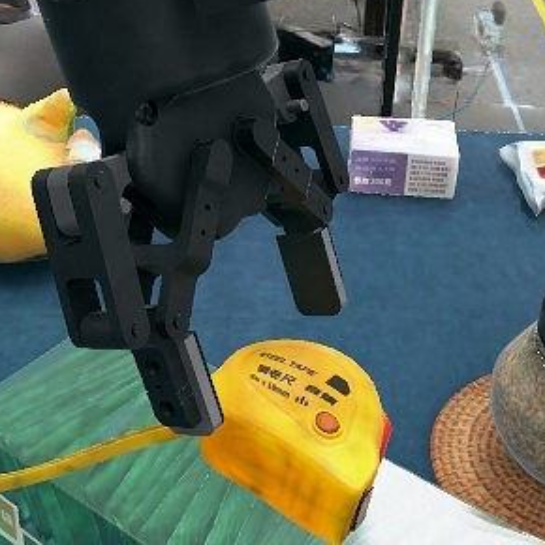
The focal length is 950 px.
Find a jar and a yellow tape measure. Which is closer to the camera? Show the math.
Jar: at (534, 399), depth ≈ 46.9 cm
Yellow tape measure: at (299, 429), depth ≈ 34.7 cm
Compare the depths: 34.7 < 46.9
Closer: yellow tape measure
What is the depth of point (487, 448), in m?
0.528
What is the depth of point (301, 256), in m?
0.395
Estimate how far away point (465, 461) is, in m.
0.519
